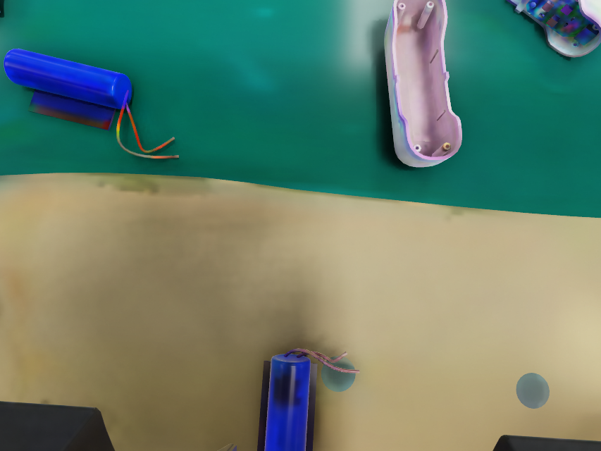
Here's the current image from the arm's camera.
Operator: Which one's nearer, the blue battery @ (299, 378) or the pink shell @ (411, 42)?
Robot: the blue battery
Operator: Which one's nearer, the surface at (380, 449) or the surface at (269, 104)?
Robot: the surface at (380, 449)
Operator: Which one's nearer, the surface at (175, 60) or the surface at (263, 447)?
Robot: the surface at (263, 447)
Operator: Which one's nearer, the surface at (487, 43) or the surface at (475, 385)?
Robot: the surface at (475, 385)
